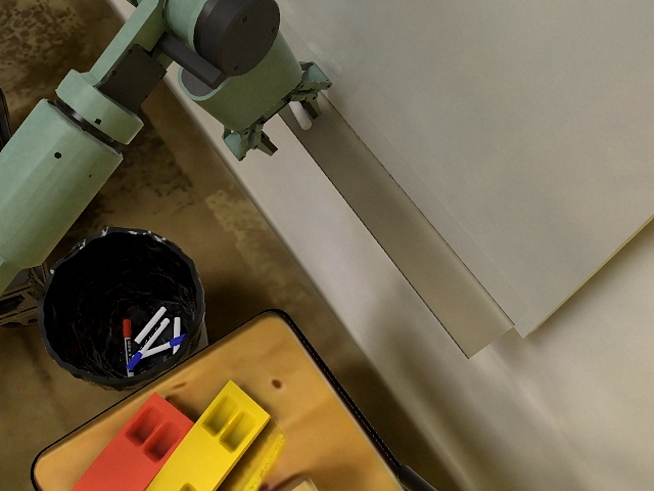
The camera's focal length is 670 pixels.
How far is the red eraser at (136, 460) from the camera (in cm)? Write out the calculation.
Actual span ≈ 5.9 cm
Opposite edges: (111, 440), (156, 476)
Span in pixels = √((156 - 111)² + (476 - 440)²) = 58 px
Distance from the camera = focal length · actual span / span in pixels = 670 · 5.9 / 58 = 68.2 cm
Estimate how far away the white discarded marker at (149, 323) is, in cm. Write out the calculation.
Actual span ≈ 11.3 cm
Opposite edges: (131, 348), (163, 307)
Span in pixels = √((163 - 131)² + (348 - 307)²) = 52 px
Distance from the camera = focal length · actual span / span in pixels = 670 · 11.3 / 52 = 145.6 cm
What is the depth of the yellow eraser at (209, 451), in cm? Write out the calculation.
Actual span ≈ 5.8 cm
Opposite edges: (187, 434), (232, 469)
Span in pixels = √((232 - 187)² + (469 - 434)²) = 57 px
Distance from the camera = focal length · actual span / span in pixels = 670 · 5.8 / 57 = 68.2 cm
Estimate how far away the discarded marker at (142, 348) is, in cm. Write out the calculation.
Actual span ≈ 13.7 cm
Opposite edges: (127, 368), (167, 319)
Span in pixels = √((167 - 127)² + (368 - 319)²) = 63 px
Distance from the camera = focal length · actual span / span in pixels = 670 · 13.7 / 63 = 145.7 cm
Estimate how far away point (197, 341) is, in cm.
123.9
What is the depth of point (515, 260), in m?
0.596
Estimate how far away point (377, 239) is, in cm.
71.1
